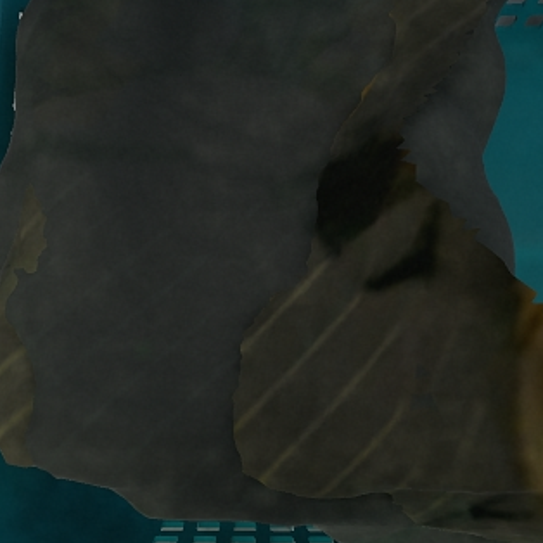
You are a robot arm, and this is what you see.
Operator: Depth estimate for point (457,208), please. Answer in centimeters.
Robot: About 14.6cm
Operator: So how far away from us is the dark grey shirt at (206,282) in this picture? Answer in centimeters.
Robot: About 13.1cm
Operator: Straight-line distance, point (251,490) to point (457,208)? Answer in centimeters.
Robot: About 8.0cm
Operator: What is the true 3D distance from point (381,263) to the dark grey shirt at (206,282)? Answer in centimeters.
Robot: About 3.8cm
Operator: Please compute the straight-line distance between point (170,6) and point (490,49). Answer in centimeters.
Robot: About 8.9cm
